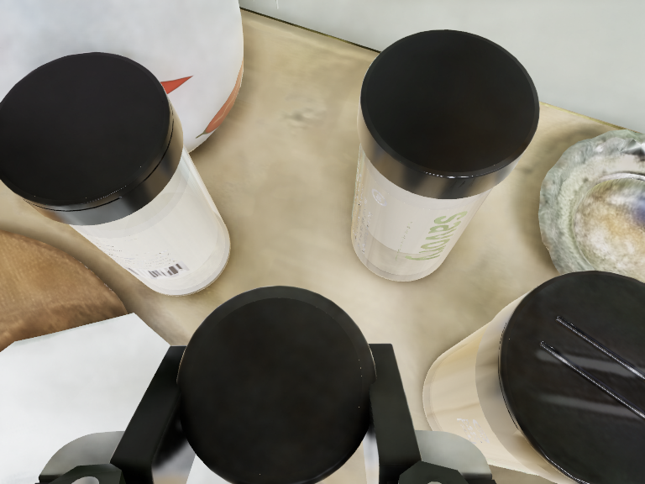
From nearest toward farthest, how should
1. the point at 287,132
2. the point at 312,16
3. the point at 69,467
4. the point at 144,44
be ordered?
the point at 69,467
the point at 144,44
the point at 287,132
the point at 312,16

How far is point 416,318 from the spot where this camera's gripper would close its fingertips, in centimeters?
11.4

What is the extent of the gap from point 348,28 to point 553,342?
22.5cm

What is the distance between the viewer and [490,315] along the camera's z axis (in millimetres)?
224

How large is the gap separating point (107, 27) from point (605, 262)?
228mm

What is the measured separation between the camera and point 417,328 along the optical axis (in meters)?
0.222

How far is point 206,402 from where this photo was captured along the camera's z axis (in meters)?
0.099

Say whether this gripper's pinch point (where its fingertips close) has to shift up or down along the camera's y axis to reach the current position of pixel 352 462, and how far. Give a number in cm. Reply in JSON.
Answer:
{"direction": "down", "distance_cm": 5.7}

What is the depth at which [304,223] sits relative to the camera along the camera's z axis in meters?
0.241

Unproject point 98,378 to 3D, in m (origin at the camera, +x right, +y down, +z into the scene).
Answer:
(-0.091, 0.055, 0.201)

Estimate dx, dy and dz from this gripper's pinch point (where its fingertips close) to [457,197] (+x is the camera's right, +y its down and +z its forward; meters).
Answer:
(0.048, -0.046, 0.020)

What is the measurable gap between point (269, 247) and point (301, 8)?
0.143 m

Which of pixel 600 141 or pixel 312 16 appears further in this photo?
pixel 312 16

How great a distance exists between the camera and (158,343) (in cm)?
20.7

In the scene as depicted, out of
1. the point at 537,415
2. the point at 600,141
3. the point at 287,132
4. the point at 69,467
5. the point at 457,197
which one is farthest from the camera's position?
the point at 287,132

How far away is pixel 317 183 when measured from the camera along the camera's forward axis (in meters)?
0.248

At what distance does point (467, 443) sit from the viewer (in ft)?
0.293

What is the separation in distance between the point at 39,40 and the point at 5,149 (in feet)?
0.152

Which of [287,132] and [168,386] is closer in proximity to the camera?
[168,386]

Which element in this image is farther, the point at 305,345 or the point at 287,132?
the point at 287,132

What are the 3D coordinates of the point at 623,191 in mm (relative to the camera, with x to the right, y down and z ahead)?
(143, -24, 236)

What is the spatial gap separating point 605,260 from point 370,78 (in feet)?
0.515

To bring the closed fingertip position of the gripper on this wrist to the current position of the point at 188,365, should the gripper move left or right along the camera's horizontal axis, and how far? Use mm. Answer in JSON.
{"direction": "left", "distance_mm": 18}

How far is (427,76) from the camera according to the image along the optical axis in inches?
5.59

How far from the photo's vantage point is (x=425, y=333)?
22.1 centimetres

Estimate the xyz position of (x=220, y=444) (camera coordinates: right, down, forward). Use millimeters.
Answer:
(-20, 39, 96)

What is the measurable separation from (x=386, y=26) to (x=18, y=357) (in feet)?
0.777
